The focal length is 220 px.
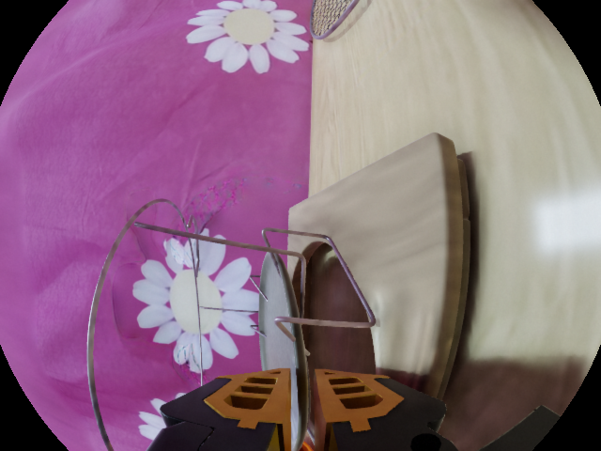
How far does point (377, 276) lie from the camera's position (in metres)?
0.090

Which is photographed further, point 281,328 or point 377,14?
point 377,14

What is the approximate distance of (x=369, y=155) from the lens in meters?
0.142

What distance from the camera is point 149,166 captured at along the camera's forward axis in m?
0.230

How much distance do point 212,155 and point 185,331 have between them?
0.762 ft

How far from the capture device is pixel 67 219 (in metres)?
0.182

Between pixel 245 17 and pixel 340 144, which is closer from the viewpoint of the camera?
pixel 340 144

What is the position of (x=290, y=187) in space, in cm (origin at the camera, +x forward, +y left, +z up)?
(28.2, 1.3, 4.9)

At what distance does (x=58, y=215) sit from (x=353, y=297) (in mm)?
380

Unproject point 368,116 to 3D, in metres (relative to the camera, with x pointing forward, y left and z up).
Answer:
(0.142, -0.049, 0.079)

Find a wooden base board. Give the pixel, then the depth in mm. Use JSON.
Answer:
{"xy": [411, 237], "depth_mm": 72}

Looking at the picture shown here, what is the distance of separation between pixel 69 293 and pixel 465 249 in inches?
16.21

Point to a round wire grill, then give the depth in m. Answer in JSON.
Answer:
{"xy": [356, 2], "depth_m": 0.121}

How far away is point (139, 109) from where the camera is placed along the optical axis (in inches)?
8.23

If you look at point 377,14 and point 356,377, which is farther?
point 377,14

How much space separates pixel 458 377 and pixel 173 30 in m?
0.434

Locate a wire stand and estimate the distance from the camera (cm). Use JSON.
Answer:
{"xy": [324, 322], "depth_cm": 8.0}

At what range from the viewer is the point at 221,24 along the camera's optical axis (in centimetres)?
21.2

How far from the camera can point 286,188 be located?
11.05 inches

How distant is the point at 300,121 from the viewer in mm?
287
